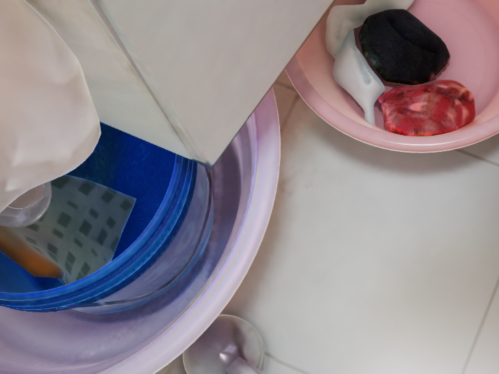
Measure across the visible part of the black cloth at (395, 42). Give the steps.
True size: about 10.9 cm
Opposite edges: (369, 16), (431, 79)
Size in the image = sqrt((431 - 369)^2 + (79 - 16)^2) = 88 px
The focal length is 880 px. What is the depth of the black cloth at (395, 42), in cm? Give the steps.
Distance from the camera = focal length * true size / size in the image = 880 * 10.9 / 88 = 109.0 cm
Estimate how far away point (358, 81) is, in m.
1.026
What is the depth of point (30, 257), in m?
0.774
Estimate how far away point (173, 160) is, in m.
1.039
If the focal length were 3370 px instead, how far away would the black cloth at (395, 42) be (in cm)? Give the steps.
Distance from the camera = focal length * true size / size in the image = 3370 * 10.9 / 88 = 417.4 cm
